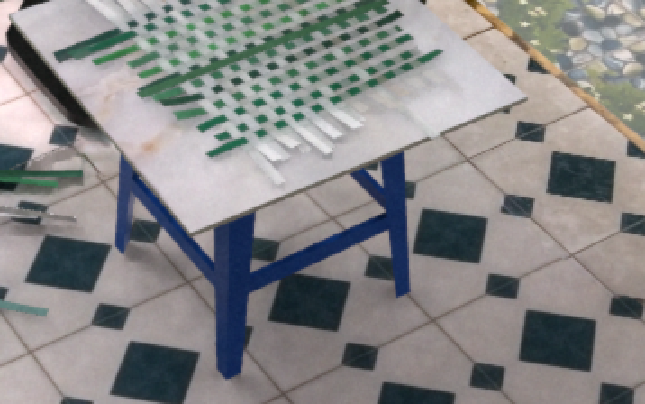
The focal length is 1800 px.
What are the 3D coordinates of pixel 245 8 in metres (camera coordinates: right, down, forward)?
(-0.126, -0.317, 2.937)

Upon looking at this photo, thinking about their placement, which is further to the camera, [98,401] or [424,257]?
[424,257]

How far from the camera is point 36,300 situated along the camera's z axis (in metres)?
3.102

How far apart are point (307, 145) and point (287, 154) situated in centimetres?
3.7

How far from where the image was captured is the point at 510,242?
324.0cm

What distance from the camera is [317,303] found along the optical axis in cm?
311.4

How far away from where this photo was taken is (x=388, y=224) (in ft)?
9.862

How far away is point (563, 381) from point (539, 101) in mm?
733

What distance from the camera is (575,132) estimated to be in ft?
11.392

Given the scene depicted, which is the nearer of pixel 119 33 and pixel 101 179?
pixel 119 33

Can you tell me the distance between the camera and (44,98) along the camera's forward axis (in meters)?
3.500

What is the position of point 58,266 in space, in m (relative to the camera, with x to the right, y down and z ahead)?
(-0.462, 0.111, 3.164)

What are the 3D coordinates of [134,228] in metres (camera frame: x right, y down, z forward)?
(-0.338, 0.047, 3.240)

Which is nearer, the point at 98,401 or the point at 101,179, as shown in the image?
the point at 98,401

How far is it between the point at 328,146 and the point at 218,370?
0.513 meters

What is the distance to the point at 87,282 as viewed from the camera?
313.7 centimetres

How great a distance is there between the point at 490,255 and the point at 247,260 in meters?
0.555

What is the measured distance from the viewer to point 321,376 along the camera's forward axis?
9.819 ft

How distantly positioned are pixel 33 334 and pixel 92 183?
1.267 ft

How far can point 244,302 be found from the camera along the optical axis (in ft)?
9.516

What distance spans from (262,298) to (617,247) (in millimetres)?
652
